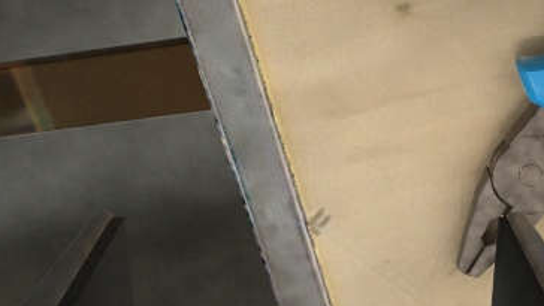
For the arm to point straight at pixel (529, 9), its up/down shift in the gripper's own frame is four centimetres up.
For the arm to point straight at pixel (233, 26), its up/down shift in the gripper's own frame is three centimetres up.
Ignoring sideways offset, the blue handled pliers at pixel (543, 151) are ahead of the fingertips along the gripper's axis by fourteen centimetres.
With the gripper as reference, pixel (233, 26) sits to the left.
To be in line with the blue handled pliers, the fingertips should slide nine centimetres to the right.
